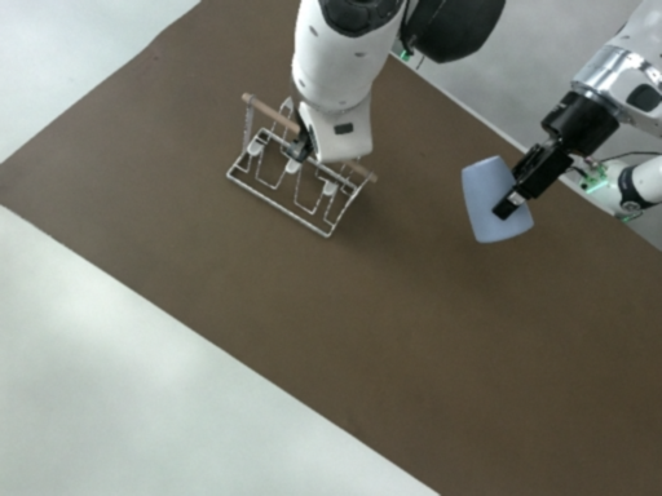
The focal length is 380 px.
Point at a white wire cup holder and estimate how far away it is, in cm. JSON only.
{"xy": [292, 165], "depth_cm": 61.1}
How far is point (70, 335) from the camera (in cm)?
60.0
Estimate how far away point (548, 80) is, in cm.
140.2
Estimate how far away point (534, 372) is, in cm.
80.4
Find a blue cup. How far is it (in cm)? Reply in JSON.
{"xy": [482, 186], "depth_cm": 51.4}
